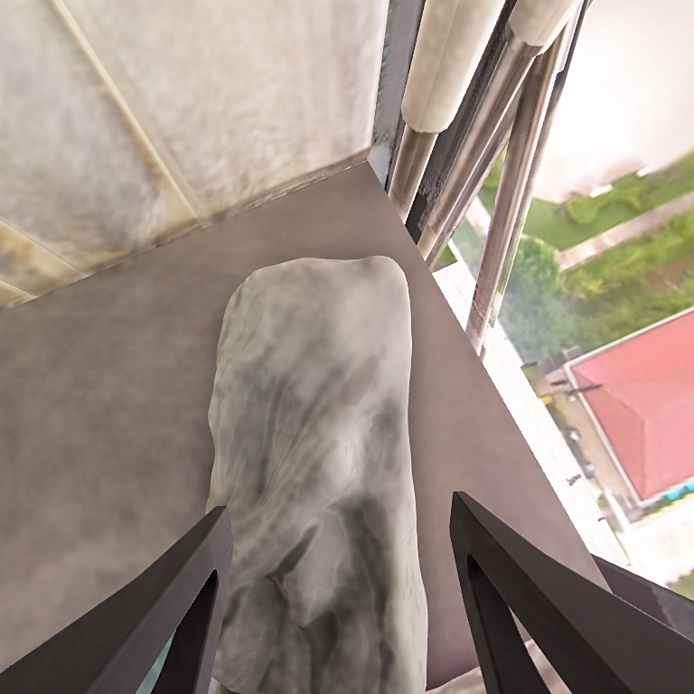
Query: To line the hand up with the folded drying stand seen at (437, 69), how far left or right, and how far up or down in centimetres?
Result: right by 3.8, up by 11.8
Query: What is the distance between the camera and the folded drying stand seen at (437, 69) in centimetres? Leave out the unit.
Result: 15.6
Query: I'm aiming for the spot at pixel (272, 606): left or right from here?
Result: left
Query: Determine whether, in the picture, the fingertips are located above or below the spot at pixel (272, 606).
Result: above
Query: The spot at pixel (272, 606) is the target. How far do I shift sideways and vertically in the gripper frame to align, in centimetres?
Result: left by 2.6, down by 6.8
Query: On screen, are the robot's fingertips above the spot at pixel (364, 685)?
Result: yes
